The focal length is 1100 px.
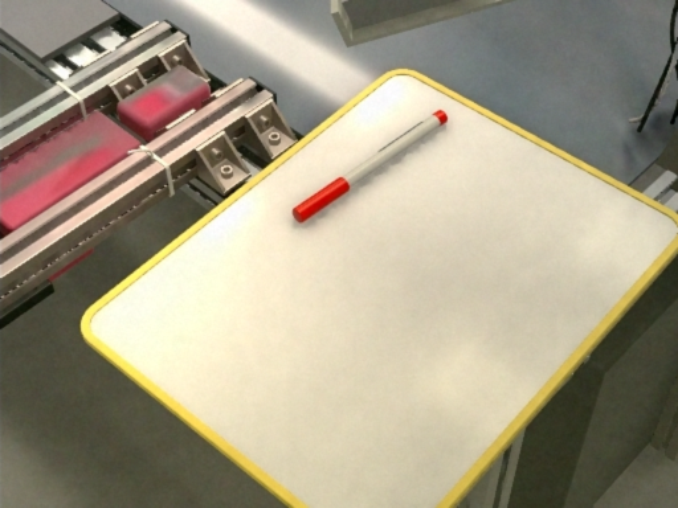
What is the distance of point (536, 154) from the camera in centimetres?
82.6

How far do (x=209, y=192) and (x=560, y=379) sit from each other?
31.1 cm

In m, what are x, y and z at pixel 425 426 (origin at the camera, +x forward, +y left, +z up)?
(0.676, -0.053, -0.106)

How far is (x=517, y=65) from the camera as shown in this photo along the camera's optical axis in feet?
2.978

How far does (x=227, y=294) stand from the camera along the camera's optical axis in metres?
0.745

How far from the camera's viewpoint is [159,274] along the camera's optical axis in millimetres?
756

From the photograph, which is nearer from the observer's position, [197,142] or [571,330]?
[571,330]

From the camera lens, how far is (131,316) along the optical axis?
28.87 inches

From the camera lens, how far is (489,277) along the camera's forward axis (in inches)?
29.57

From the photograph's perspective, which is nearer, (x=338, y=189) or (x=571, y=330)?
(x=571, y=330)

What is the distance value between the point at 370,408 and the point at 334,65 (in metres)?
0.339

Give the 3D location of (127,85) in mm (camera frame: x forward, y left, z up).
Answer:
(880, 169, 135)

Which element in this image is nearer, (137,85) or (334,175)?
(334,175)

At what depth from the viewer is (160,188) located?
824 mm

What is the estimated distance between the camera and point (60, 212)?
783mm

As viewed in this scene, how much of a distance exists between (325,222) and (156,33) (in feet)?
0.810

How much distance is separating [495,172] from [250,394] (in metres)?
0.258
